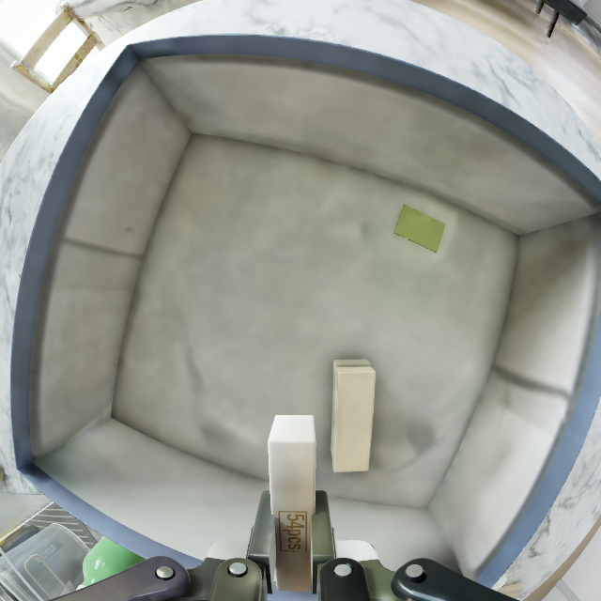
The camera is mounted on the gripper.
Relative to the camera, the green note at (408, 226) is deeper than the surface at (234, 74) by 8 centimetres.
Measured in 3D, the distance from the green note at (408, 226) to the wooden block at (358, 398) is 13 centimetres.
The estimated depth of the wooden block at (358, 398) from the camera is 18 centimetres.
